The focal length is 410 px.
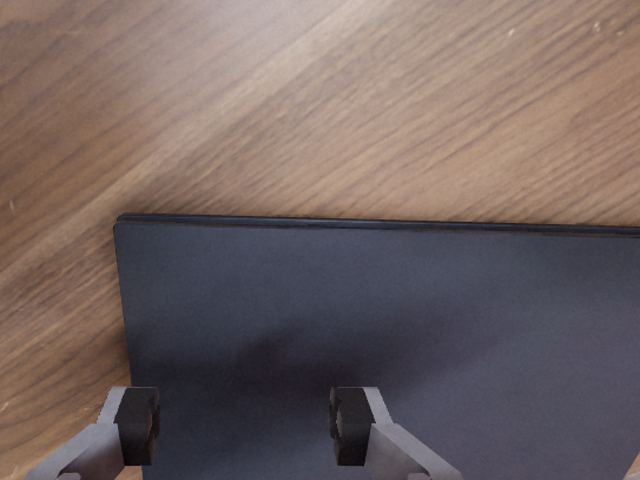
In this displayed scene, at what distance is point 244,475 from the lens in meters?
0.246

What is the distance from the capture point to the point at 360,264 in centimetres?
20.1

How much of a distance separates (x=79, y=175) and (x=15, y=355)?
11.8 cm

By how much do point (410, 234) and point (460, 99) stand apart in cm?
6.1

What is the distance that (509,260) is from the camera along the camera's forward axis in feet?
0.698

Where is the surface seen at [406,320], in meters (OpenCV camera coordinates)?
(0.040, 0.041, 0.217)

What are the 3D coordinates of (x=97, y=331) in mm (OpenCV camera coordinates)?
(-125, 51, 209)

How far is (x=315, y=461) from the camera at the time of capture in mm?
249

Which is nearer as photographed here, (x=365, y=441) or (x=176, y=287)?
(x=365, y=441)

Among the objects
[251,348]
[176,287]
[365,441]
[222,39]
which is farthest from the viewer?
[251,348]

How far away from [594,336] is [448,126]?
5.34 inches

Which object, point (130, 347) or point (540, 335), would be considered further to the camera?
point (540, 335)

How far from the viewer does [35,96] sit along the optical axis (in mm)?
161

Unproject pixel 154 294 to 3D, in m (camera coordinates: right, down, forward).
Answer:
(-0.082, 0.027, 0.189)

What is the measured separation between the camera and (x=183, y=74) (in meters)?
0.170

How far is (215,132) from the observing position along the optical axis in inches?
7.12

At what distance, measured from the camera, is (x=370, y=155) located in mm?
198

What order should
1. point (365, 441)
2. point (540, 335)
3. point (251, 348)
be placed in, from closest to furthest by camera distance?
point (365, 441) < point (251, 348) < point (540, 335)

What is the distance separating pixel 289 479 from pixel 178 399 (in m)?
0.093

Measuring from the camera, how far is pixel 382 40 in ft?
0.591

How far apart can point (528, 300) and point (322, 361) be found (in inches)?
4.14

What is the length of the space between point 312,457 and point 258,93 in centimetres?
20.7
